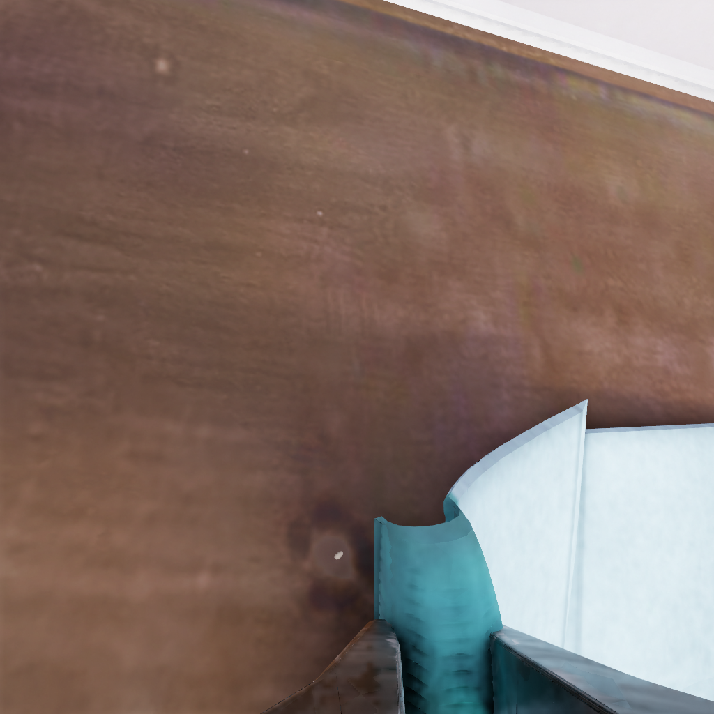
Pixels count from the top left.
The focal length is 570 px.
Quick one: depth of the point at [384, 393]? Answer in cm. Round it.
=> 15 cm
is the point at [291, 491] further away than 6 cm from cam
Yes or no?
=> yes
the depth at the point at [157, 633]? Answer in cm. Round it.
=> 12 cm
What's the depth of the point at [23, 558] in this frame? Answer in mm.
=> 115 mm
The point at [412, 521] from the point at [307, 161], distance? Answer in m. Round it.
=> 0.10 m
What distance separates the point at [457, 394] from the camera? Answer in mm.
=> 154 mm
